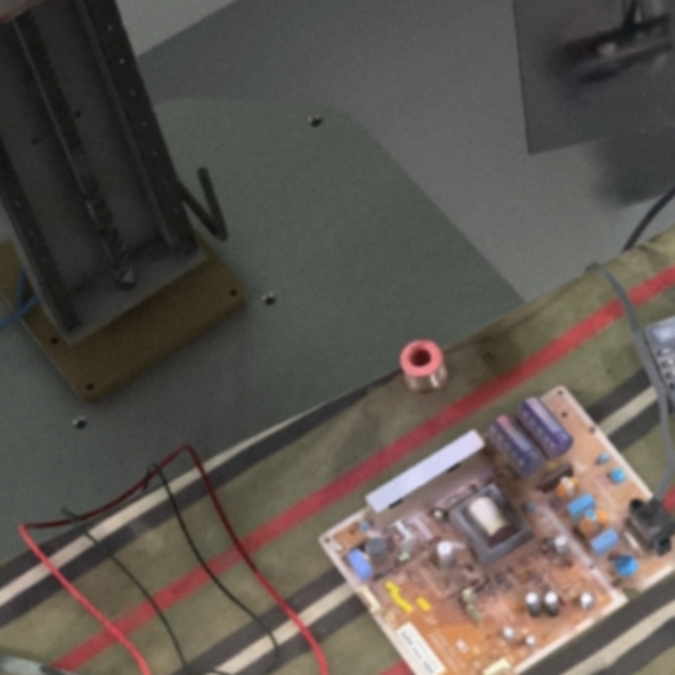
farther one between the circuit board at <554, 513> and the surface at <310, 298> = surface at <310, 298>
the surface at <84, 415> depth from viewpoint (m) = 2.3
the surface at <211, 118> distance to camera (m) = 2.4
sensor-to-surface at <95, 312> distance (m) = 2.3
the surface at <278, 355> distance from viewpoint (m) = 2.3
